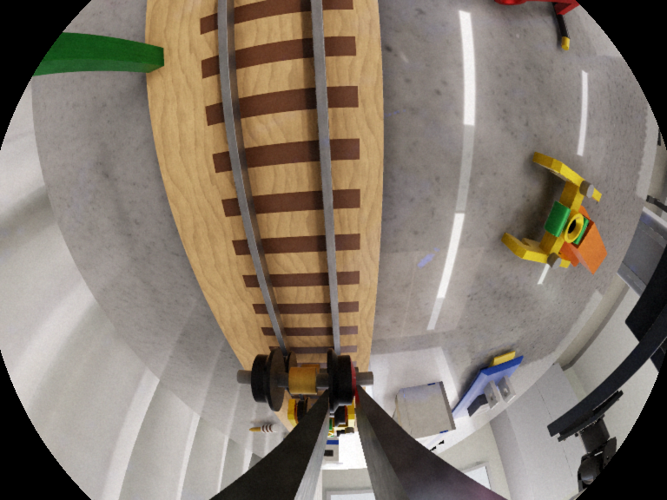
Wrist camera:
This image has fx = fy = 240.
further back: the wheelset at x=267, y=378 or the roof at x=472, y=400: The roof.
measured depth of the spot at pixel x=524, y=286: 15 cm.
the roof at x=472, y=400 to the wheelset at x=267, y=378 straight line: 29 cm.
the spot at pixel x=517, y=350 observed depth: 20 cm.
